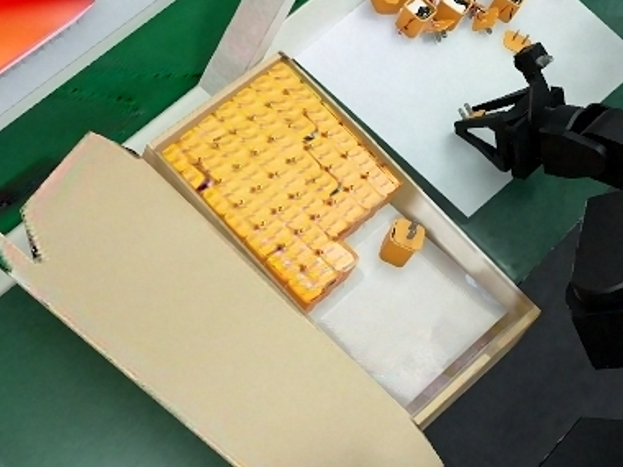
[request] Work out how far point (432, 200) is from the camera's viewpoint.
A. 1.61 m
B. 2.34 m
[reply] B
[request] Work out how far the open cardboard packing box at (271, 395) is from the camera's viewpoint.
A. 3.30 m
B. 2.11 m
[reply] B
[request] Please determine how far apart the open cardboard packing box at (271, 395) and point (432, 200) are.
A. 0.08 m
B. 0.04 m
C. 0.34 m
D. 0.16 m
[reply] C
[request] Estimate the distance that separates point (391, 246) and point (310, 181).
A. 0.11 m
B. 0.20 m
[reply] A
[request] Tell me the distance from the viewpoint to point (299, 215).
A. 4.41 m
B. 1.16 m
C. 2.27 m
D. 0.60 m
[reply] C
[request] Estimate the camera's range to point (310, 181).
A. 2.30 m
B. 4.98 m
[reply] A
